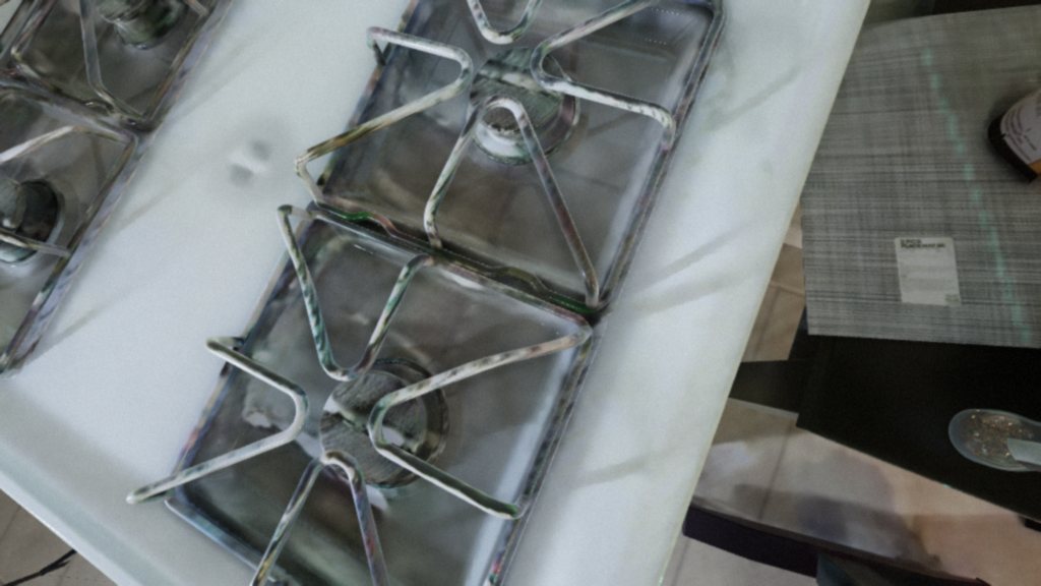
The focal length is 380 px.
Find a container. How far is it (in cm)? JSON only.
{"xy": [982, 446], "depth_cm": 29.3}
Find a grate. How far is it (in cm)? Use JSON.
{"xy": [543, 78], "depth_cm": 22.0}
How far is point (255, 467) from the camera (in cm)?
26.7
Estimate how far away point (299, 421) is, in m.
0.21
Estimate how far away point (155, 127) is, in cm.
31.7
